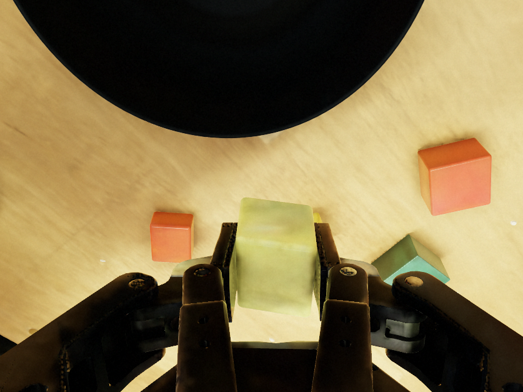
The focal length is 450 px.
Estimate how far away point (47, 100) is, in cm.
26.9
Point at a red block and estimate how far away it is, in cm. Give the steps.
Pixel: (468, 175)
Edge pixels: (419, 184), (491, 168)
Span in pixels = √((491 − 419)² + (184 − 168)²) = 74 px
True span ≈ 4.5 cm
Depth = focal length × true span ÷ span in pixels = 450 × 4.5 ÷ 74 = 27.4 cm
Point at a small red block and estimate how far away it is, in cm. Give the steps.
Pixel: (164, 241)
Edge pixels: (171, 212), (171, 262)
Span in pixels = 262 − 212 = 50 px
True span ≈ 3.6 cm
Depth = focal length × true span ÷ span in pixels = 450 × 3.6 ÷ 50 = 32.4 cm
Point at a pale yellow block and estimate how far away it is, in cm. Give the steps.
Pixel: (264, 234)
Edge pixels: (269, 311), (280, 202)
Span in pixels = √((280 − 269)² + (311 − 202)²) = 110 px
True span ≈ 4.2 cm
Depth = focal length × true span ÷ span in pixels = 450 × 4.2 ÷ 110 = 17.2 cm
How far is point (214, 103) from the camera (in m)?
0.229
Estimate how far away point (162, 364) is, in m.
0.412
